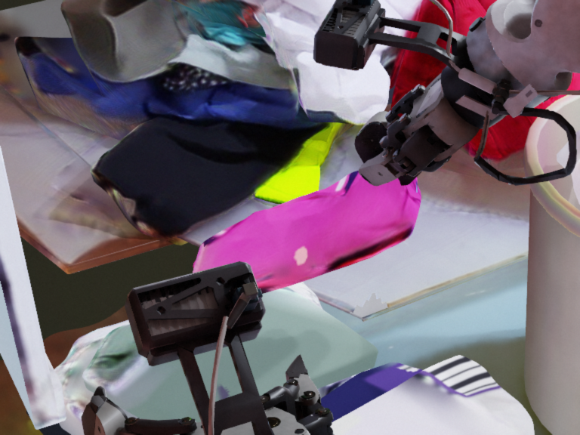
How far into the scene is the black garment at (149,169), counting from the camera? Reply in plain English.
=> Around 4.8 feet.
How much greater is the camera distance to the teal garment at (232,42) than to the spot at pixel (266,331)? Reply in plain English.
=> Just about 1.0 feet.
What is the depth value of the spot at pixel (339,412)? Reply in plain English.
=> It's about 3.7 feet away.
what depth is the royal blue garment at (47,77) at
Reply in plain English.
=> Roughly 5.3 feet from the viewpoint.
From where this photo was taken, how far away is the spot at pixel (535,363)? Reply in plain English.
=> The camera is 4.1 feet from the spot at pixel (535,363).
